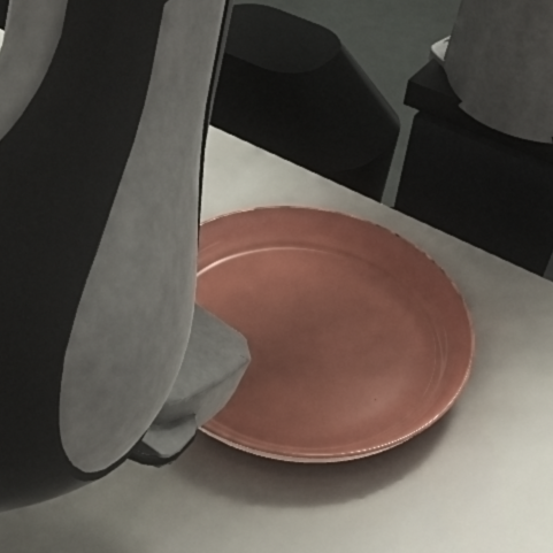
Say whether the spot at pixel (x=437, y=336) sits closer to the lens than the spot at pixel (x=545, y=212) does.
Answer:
Yes.
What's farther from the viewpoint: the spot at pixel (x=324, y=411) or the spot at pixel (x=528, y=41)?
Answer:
spot at pixel (x=528, y=41)
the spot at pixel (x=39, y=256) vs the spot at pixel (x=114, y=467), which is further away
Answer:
spot at pixel (x=114, y=467)
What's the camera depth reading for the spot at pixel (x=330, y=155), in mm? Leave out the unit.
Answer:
808
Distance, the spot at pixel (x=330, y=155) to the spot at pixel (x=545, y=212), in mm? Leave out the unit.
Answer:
193
